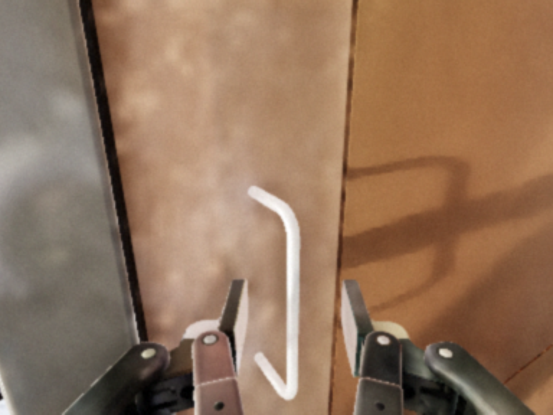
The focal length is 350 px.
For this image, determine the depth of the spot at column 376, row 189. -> 8.0 in
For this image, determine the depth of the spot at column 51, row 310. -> 4.3 in
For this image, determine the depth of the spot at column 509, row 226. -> 11.9 in
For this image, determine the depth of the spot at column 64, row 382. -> 4.6 in
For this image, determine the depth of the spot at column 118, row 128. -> 5.0 in
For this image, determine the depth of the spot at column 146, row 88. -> 5.0 in
